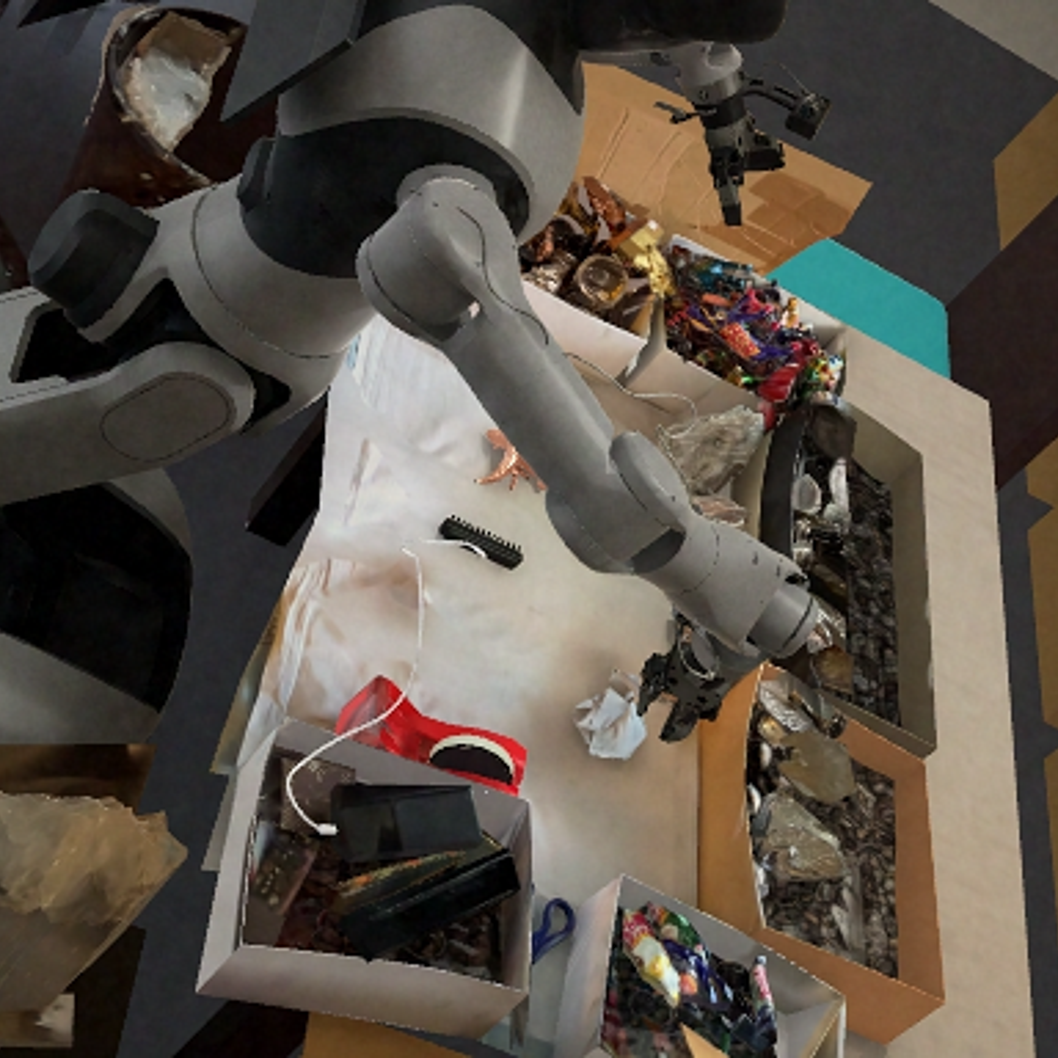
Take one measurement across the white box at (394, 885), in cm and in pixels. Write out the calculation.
Physical size ~ 31.6 cm
Endpoints: (223, 851), (531, 912)
Apparent size = sqrt((531 - 223)**2 + (912 - 851)**2) = 314 px
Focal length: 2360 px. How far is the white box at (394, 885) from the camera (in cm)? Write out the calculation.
Depth = focal length * physical size / apparent size = 2360 * 31.6 / 314 = 237.5 cm
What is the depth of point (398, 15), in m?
2.264
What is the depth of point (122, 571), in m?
3.126
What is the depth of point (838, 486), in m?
3.031
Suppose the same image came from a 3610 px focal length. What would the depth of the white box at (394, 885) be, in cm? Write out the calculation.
Depth = focal length * physical size / apparent size = 3610 * 31.6 / 314 = 363.3 cm
